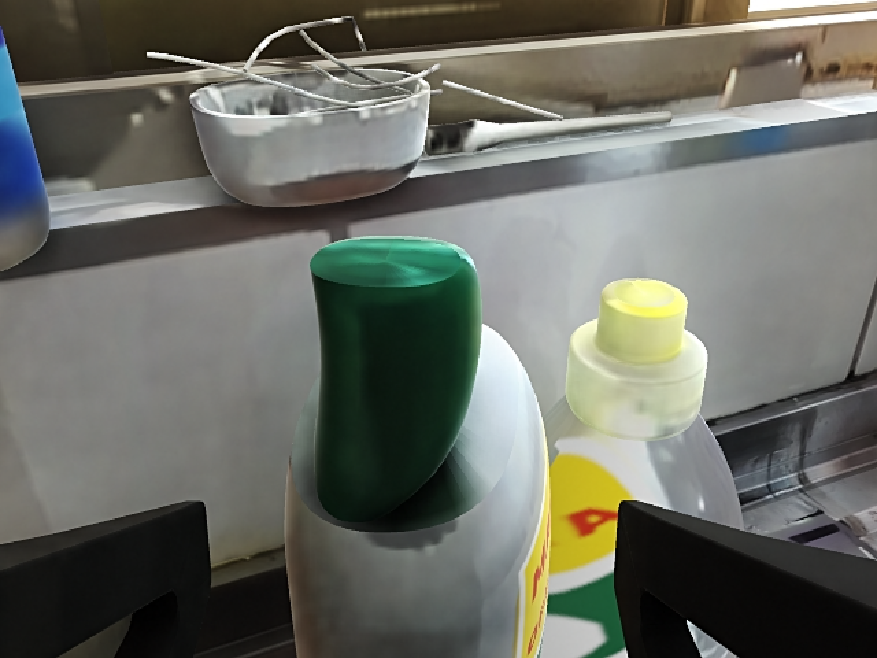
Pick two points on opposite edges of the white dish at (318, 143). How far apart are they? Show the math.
Real size: about 9.7 cm
Edges: (197, 135), (441, 90)
Size in the image = sqrt((441 - 197)^2 + (135 - 90)^2) = 248 px
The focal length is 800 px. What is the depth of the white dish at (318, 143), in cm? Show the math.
Depth = focal length * real size / size in the image = 800 * 9.7 / 248 = 31.3 cm
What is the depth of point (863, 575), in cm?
6.4
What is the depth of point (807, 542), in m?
0.474
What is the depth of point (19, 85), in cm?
32.5
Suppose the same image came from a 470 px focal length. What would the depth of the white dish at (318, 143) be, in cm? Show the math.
Depth = focal length * real size / size in the image = 470 * 9.7 / 248 = 18.4 cm
